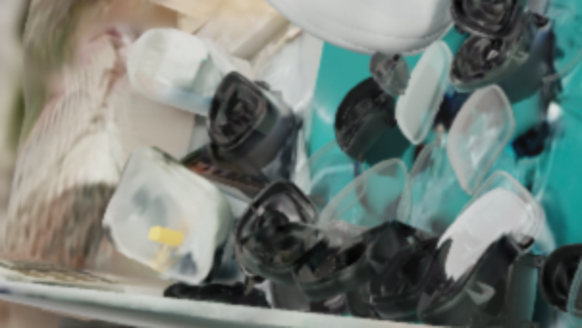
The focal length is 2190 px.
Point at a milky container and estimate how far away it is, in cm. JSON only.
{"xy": [158, 209], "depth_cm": 308.9}
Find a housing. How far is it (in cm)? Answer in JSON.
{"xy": [274, 251], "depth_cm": 283.5}
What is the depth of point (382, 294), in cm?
271.6
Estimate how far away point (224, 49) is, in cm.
320.0
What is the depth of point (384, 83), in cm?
282.0
